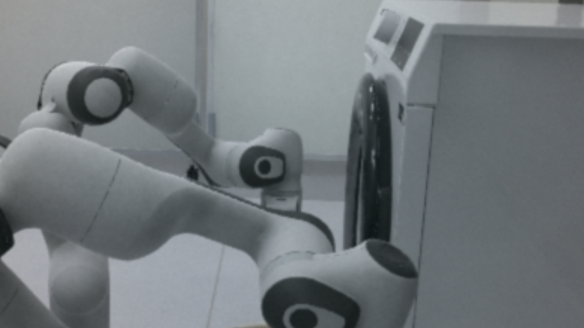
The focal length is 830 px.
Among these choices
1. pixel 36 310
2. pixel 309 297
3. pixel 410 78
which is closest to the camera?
pixel 309 297

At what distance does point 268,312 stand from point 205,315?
4.117 ft

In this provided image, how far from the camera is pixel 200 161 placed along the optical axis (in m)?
1.741

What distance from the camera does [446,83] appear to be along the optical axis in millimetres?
1197

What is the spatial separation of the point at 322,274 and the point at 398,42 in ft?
1.857

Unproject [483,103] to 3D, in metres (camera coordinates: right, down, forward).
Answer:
(0.272, -0.086, 1.205)

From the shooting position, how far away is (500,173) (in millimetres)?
1231

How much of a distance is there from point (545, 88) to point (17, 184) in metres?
0.745

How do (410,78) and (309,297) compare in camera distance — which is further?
(410,78)

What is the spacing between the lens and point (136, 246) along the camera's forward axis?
878 millimetres

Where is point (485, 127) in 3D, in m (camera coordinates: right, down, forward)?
(0.276, -0.052, 1.213)

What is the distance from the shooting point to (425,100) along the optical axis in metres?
1.201

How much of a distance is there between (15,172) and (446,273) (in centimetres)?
69.0

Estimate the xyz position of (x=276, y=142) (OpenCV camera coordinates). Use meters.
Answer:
(-0.034, -0.045, 1.718)

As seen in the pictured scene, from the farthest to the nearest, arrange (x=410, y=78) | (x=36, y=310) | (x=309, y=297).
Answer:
(x=410, y=78)
(x=36, y=310)
(x=309, y=297)

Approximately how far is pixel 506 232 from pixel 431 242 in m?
0.111

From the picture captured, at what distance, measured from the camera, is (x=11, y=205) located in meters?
0.849

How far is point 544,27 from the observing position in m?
1.177

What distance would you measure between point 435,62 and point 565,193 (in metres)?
0.275

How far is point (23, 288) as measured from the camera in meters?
0.979

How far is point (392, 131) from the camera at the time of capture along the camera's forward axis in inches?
52.88

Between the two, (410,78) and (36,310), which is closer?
(36,310)
